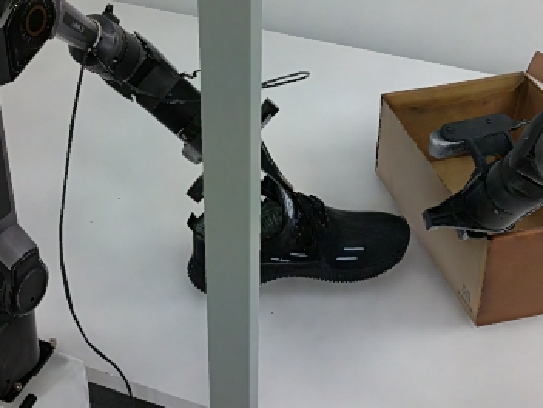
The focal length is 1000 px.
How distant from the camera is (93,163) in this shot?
1.416 metres

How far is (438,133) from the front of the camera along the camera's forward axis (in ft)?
3.419

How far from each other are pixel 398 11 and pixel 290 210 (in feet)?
1.928

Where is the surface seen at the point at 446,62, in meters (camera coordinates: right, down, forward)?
(0.285, -0.230, 1.635)

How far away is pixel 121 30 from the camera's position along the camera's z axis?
1058 mm

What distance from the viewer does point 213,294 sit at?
805 millimetres

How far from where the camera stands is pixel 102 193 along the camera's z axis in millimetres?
1359

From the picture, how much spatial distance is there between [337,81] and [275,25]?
0.636 ft

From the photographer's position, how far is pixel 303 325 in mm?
1163

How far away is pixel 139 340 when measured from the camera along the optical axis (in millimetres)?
1141

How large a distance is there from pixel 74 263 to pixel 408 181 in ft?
1.425

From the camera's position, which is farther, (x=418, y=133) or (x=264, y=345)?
(x=418, y=133)

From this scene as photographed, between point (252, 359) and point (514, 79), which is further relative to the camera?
point (514, 79)

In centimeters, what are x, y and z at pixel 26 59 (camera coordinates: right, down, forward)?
(-21.9, -12.9, 88.7)

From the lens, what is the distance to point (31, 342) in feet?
3.497

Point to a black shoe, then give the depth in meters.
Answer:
(340, 235), 1.175 meters

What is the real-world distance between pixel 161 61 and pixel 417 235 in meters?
0.409

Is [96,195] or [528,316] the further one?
[96,195]
